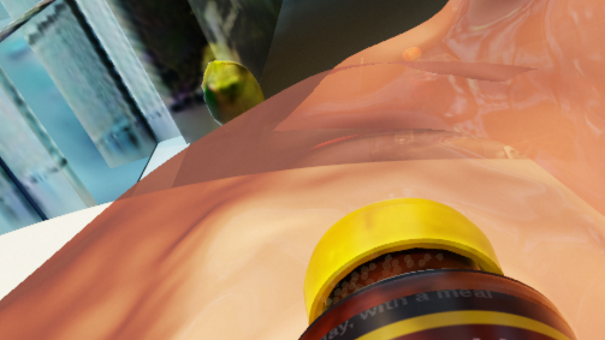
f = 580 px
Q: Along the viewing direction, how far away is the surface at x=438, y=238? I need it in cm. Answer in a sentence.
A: The range from the camera to the surface at x=438, y=238 is 10.3 centimetres.
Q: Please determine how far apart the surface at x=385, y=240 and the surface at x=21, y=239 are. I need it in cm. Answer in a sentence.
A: As the crow flies, the surface at x=385, y=240 to the surface at x=21, y=239 is 22.9 centimetres.
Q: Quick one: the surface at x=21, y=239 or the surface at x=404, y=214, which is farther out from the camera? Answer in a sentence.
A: Of the surface at x=404, y=214 and the surface at x=21, y=239, the camera is farther from the surface at x=21, y=239.
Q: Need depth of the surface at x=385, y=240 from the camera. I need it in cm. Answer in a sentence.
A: The distance between the lens and the surface at x=385, y=240 is 10.3 centimetres.
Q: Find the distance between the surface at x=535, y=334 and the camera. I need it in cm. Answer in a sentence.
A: Looking through the camera, the surface at x=535, y=334 is about 7.9 centimetres away.
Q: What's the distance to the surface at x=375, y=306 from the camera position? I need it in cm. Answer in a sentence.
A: The surface at x=375, y=306 has a depth from the camera of 8.5 centimetres.
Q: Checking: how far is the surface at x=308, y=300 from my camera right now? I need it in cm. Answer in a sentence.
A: Judging by eye, the surface at x=308, y=300 is 11.3 centimetres from the camera.
